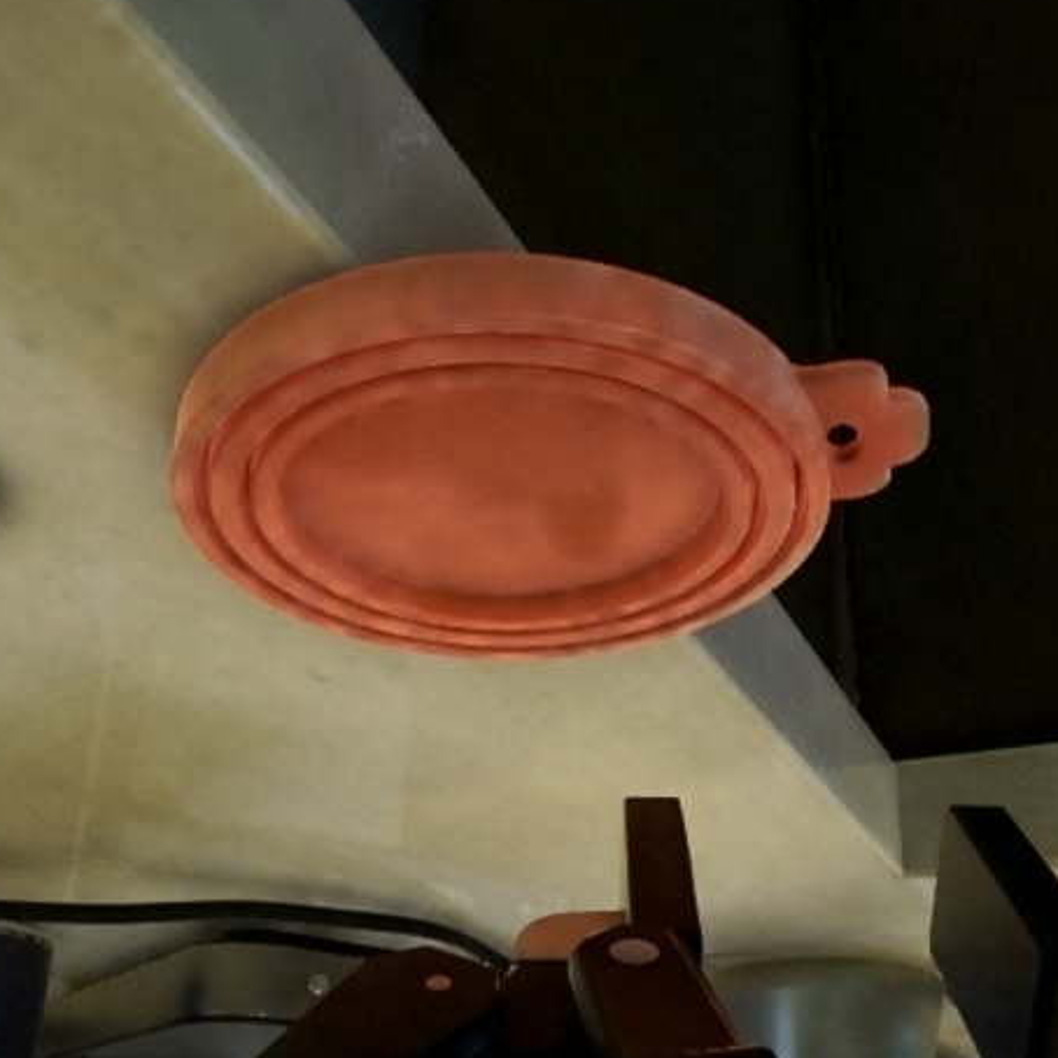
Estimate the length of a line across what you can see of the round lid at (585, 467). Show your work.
True span ~ 8.8 cm
Edge pixels: (179, 413), (831, 500)
Apparent span = sqrt((831 - 179)**2 + (500 - 413)**2) = 658 px
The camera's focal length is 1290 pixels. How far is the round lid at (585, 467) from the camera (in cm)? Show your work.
Distance = focal length * true span / apparent span = 1290 * 8.8 / 658 = 17.3 cm
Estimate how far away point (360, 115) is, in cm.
16.1
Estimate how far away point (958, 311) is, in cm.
48.6
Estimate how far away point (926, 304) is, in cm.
49.3
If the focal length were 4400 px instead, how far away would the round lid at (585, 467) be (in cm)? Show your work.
Distance = focal length * true span / apparent span = 4400 * 8.8 / 658 = 58.8 cm
